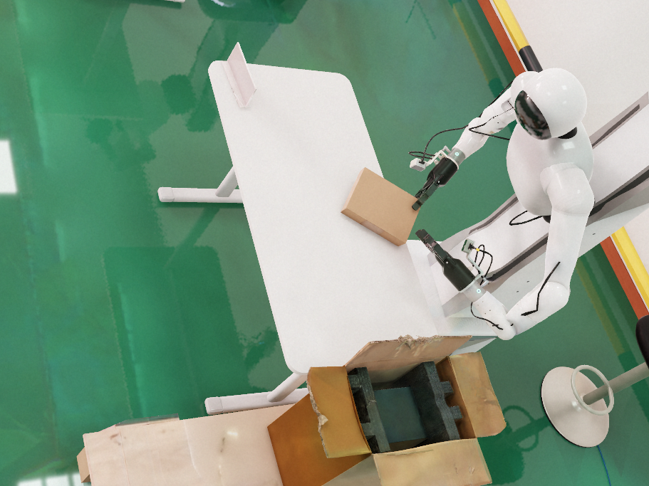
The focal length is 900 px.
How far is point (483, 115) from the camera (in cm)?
320.7
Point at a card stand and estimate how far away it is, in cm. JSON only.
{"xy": [240, 72], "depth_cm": 310.4}
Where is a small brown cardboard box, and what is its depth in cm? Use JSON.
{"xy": [392, 208], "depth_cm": 307.8}
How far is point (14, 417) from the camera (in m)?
2.92
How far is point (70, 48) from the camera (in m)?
3.79
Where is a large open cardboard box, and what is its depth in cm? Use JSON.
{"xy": [318, 445], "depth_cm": 281.6}
